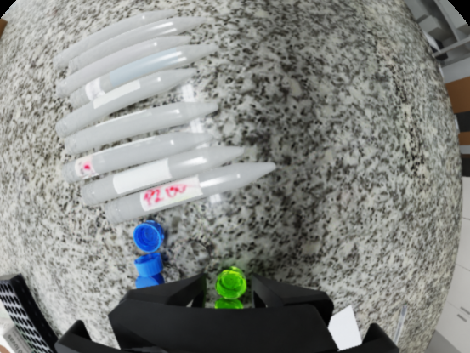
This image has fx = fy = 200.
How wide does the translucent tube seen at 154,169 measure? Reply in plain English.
For the translucent tube seen at 154,169, the width is 0.015 meters.
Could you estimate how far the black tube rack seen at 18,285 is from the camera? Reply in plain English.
Relative to the camera, the black tube rack seen at 18,285 sits at a depth of 0.137 meters.
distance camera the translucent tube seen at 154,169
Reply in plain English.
The translucent tube seen at 154,169 has a depth from the camera of 0.117 meters.
